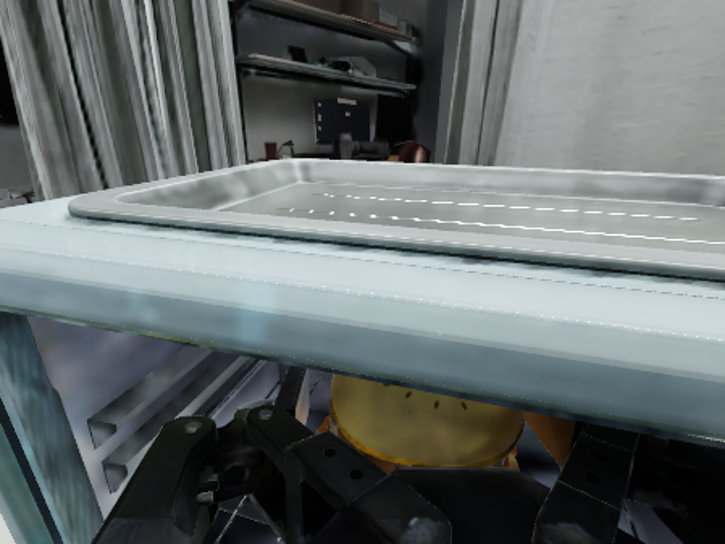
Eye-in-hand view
How far are the surface at (157, 75) and the metal tray @ (690, 230) from each other in inches? Return JSON. Answer: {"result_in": 72.3}
How far is the metal tray @ (690, 230) from me, looking through this camera in inches? Return JSON. Answer: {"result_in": 5.2}
What's the distance to the surface at (157, 75) from the camera position in inches? Return JSON. Answer: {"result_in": 61.5}
camera to the surface at (70, 138) distance pls
Answer in inches. Return JSON. Answer: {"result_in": 58.4}
Tell me how far it is between the surface at (467, 142) and the surface at (557, 307). Answer in inches. Return JSON. Answer: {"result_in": 49.2}
Please tell me the depth of the surface at (557, 307) as seen from the camera. Answer in inches. Return JSON. Answer: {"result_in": 2.3}
